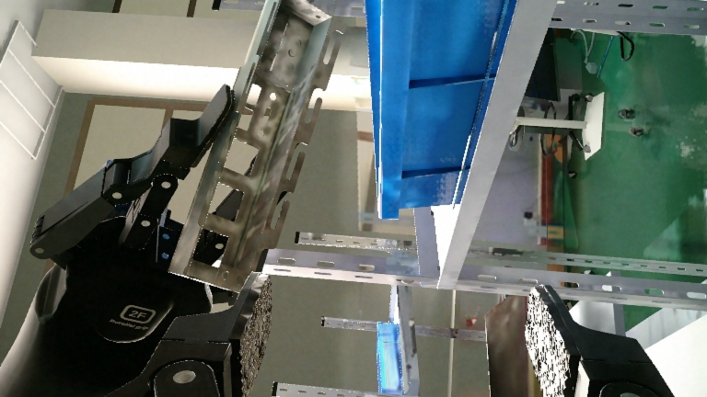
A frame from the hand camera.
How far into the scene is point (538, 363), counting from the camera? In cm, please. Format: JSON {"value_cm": 14.5}
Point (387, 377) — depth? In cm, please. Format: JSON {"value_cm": 205.1}
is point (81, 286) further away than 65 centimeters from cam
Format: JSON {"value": false}
